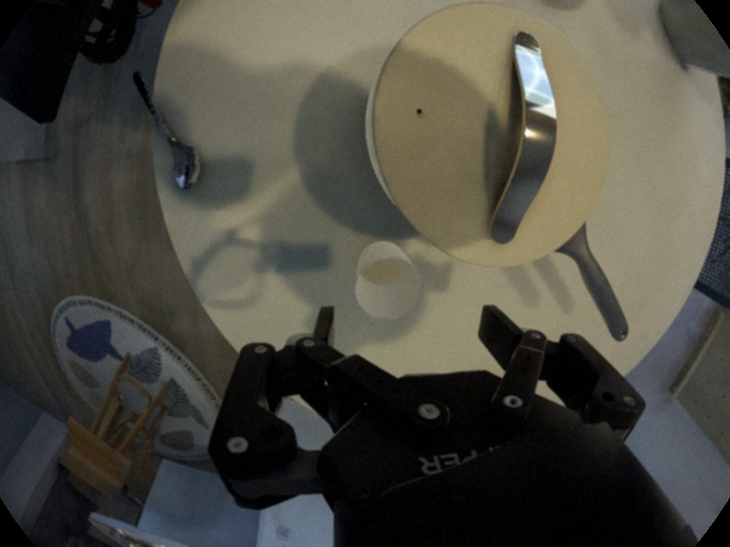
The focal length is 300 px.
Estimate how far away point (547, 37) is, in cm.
13.5
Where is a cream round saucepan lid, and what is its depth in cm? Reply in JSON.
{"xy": [481, 165], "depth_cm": 17.7}
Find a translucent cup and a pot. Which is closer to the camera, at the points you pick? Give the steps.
Translucent cup: at (394, 292), depth ≈ 33.6 cm
Pot: at (585, 254), depth ≈ 22.3 cm
Depths: 22.3 < 33.6
Closer to the camera: pot
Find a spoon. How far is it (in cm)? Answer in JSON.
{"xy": [191, 166], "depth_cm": 27.2}
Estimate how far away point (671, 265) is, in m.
0.38
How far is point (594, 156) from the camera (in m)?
0.17
